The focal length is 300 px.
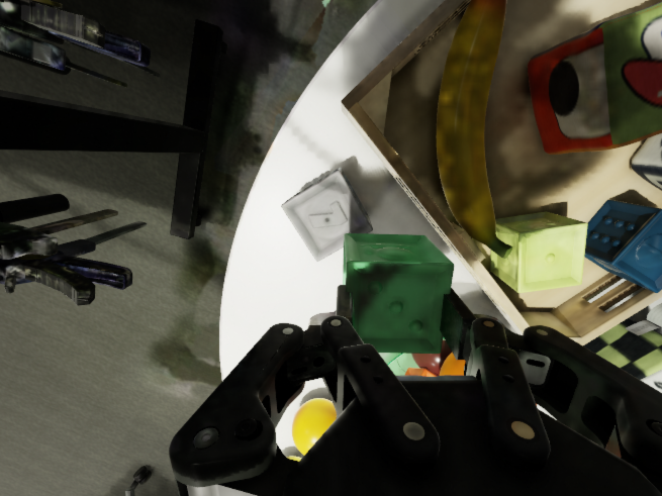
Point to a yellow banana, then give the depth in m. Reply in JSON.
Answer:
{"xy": [475, 197], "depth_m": 0.241}

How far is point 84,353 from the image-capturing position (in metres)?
1.263

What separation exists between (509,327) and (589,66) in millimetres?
247

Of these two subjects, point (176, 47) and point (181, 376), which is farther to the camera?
point (181, 376)

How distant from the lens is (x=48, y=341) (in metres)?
1.256

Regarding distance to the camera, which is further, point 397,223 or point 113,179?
point 113,179

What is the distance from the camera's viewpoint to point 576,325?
275 millimetres

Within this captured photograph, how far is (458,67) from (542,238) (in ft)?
0.483

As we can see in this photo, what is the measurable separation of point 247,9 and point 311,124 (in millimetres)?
866

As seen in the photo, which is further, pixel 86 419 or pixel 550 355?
pixel 86 419

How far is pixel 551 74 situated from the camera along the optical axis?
0.220 m

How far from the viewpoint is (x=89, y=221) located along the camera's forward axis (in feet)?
1.329

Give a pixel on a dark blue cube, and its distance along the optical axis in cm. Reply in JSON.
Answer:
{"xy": [648, 230], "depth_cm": 23.1}

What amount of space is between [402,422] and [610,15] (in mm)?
346

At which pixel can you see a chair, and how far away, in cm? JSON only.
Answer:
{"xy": [144, 477], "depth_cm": 138.7}

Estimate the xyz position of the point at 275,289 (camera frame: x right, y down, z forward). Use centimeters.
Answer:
(-5.7, 4.4, 32.2)

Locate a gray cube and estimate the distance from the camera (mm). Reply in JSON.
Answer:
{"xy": [320, 234], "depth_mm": 250}

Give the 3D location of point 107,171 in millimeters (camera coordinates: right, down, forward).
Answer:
(-726, -249, 1050)

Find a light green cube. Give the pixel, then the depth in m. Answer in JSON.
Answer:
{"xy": [535, 249], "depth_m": 0.240}

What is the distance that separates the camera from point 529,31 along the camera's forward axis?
240 millimetres

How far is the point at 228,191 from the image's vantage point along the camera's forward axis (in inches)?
41.12

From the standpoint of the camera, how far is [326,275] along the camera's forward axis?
0.314 m
